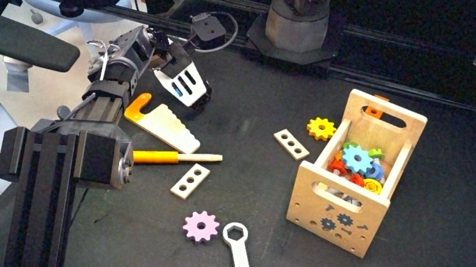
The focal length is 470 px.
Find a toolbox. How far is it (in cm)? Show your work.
Location: (311, 209)
Edges: (319, 236), (386, 101)
Apparent size = √((386 − 319)² + (236 − 101)²) = 151 px
True size ≈ 23.9 cm
Distance = focal length × true size ÷ apparent size = 470 × 23.9 ÷ 151 = 74.4 cm
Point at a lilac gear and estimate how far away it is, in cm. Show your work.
Location: (201, 233)
Edges: (182, 229), (219, 226)
Apparent size = √((219 − 182)² + (229 − 226)²) = 37 px
True size ≈ 5.4 cm
Distance = focal length × true size ÷ apparent size = 470 × 5.4 ÷ 37 = 68.6 cm
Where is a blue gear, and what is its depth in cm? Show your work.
Location: (358, 167)
Edges: (342, 150), (370, 169)
Apparent size = √((370 − 342)² + (169 − 150)²) = 34 px
True size ≈ 5.3 cm
Distance = focal length × true size ÷ apparent size = 470 × 5.3 ÷ 34 = 73.3 cm
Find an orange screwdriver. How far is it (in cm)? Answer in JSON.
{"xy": [175, 157], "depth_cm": 78.2}
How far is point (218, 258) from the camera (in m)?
0.674
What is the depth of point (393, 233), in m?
0.723
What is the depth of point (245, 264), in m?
0.658
